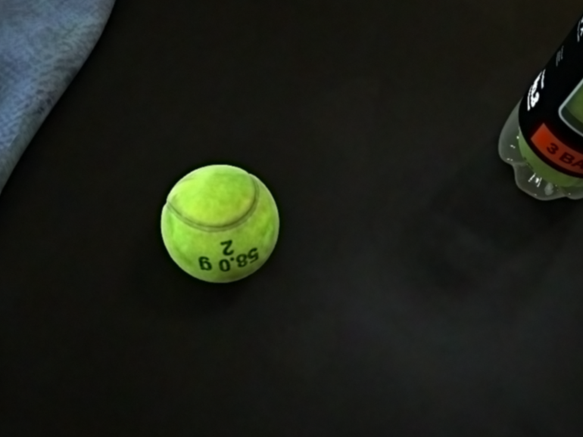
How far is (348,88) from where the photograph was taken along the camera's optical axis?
0.54m

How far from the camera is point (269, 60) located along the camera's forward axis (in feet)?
1.79

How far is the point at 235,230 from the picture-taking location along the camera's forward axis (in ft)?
1.37

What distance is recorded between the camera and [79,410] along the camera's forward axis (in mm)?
426

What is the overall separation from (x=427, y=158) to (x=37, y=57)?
0.845 ft

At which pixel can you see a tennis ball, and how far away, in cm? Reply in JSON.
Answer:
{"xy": [225, 242], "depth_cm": 41.8}

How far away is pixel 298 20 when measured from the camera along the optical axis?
0.56 m

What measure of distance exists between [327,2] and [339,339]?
0.815ft

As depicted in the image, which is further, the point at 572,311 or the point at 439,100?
the point at 439,100

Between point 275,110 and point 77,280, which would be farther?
point 275,110

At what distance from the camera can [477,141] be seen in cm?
54.0

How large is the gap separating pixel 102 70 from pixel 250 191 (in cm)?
16.1

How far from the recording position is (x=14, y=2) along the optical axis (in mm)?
519

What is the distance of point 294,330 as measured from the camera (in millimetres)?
464

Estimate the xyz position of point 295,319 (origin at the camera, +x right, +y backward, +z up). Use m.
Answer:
(0.002, -0.467, -0.059)

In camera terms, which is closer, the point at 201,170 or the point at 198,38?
the point at 201,170

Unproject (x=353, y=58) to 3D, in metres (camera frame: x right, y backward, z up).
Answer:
(0.042, -0.555, 0.110)

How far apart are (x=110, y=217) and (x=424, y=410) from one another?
0.22 metres
